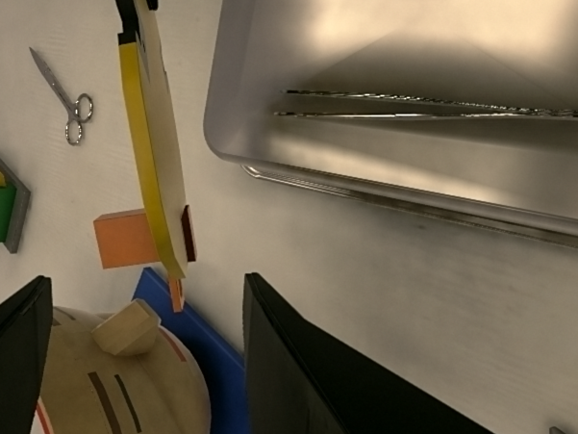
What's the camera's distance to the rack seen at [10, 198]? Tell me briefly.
Somewhere near 46.7 cm.
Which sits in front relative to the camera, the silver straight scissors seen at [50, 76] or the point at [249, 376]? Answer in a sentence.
That's the point at [249, 376].
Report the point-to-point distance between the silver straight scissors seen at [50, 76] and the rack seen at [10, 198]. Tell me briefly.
Estimated: 14.0 cm.
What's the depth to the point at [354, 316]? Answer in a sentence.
The camera is 27.5 cm from the point at [354, 316].
